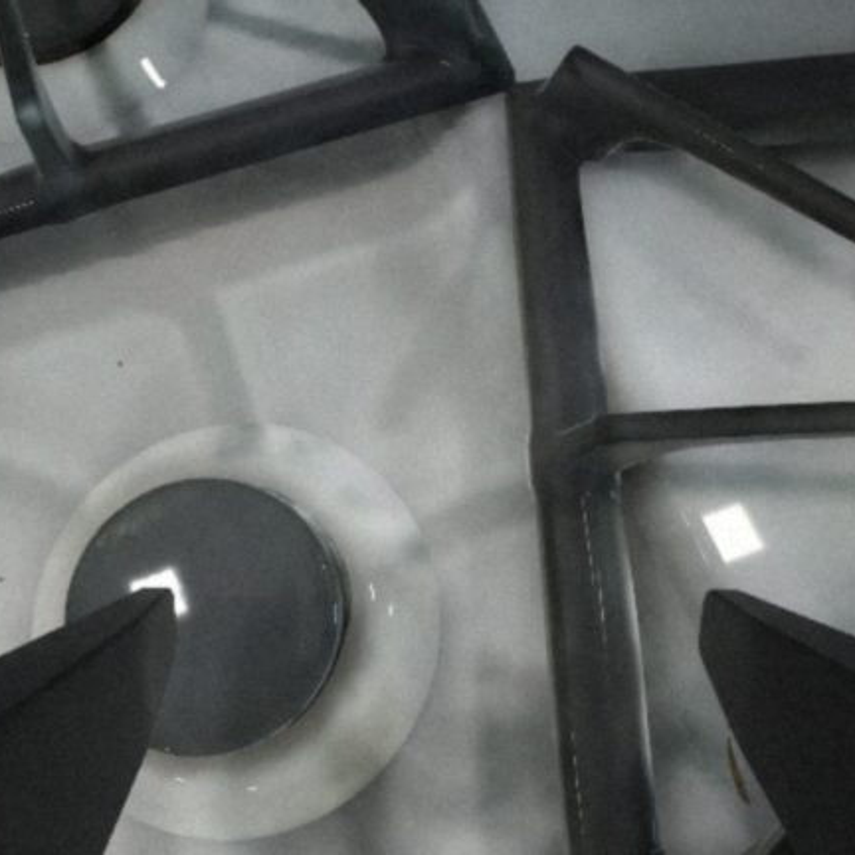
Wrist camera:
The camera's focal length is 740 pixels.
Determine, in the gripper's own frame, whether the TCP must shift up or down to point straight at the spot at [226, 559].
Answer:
down
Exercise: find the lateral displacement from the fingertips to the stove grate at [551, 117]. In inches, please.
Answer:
right 1.5
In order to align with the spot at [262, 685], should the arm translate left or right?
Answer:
left
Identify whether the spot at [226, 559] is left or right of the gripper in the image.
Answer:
left
